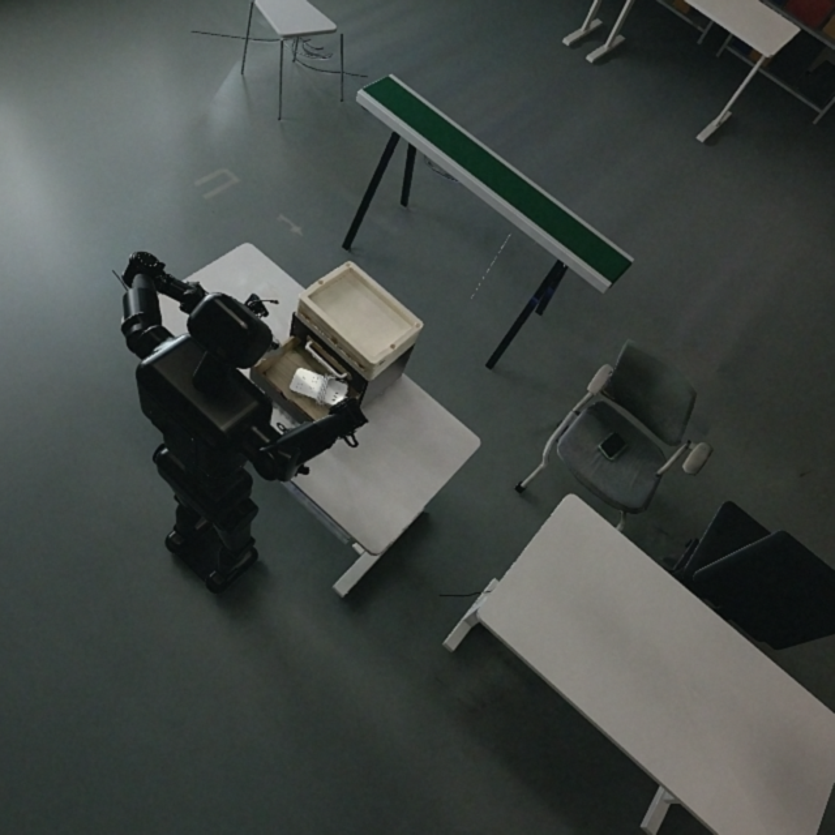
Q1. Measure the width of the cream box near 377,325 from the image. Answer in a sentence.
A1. I'd say 0.37 m.

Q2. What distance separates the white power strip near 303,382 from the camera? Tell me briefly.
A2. Roughly 2.33 m from the viewpoint.

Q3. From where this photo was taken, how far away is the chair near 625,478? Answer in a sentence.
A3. I'd estimate 2.90 m.

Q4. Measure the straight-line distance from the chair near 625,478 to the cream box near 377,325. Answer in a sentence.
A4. My estimate is 1.34 m.

